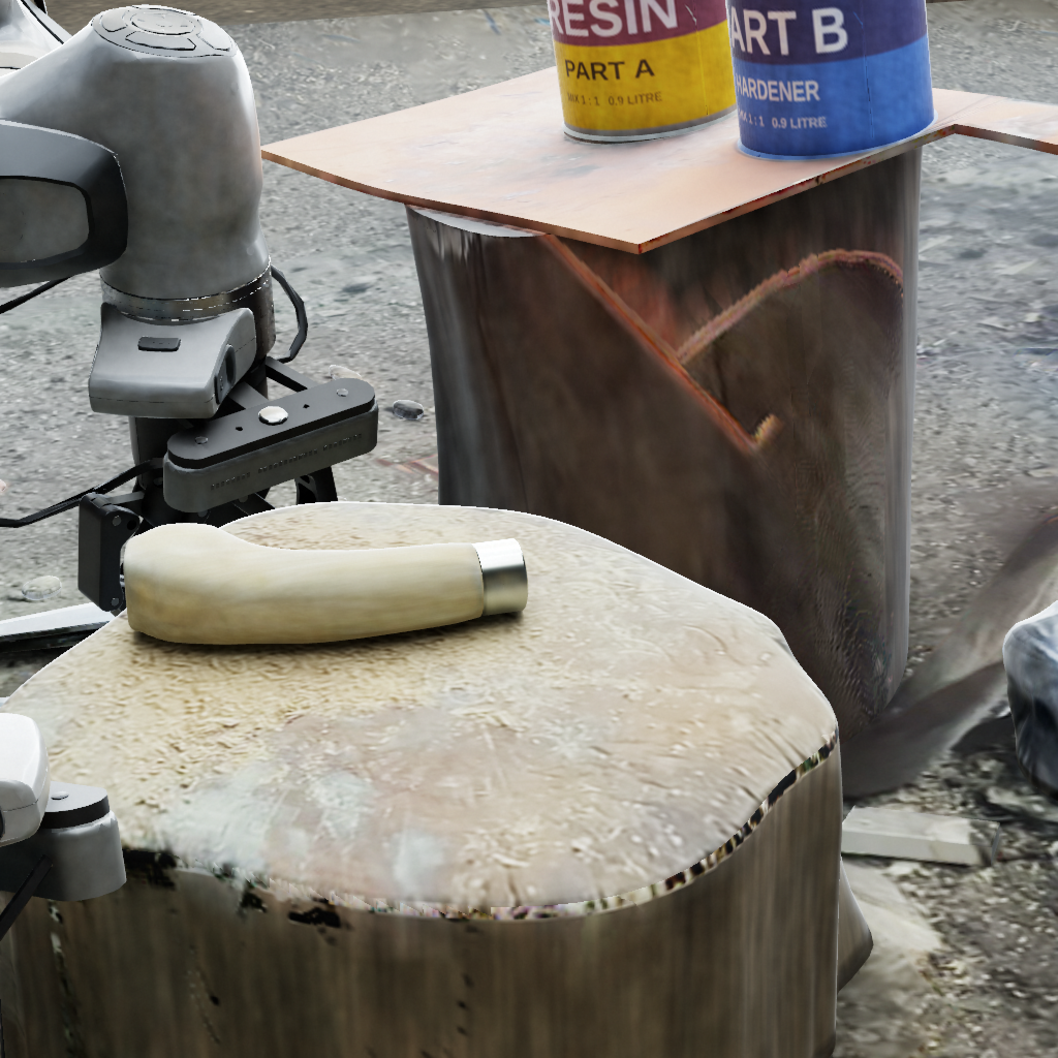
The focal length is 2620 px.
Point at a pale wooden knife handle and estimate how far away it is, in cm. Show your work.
Position in the image: (172, 585)
Opposite edges: (124, 581), (527, 594)
Apparent size = √((527 - 124)² + (594 - 581)²) = 403 px
Real size ≈ 16.6 cm
Distance from the camera = focal length · real size / apparent size = 2620 · 16.6 / 403 = 107.9 cm
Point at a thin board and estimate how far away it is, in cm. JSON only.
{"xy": [521, 143], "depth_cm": 139.0}
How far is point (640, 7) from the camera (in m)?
1.32
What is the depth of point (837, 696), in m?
1.34
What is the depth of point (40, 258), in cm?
128.7
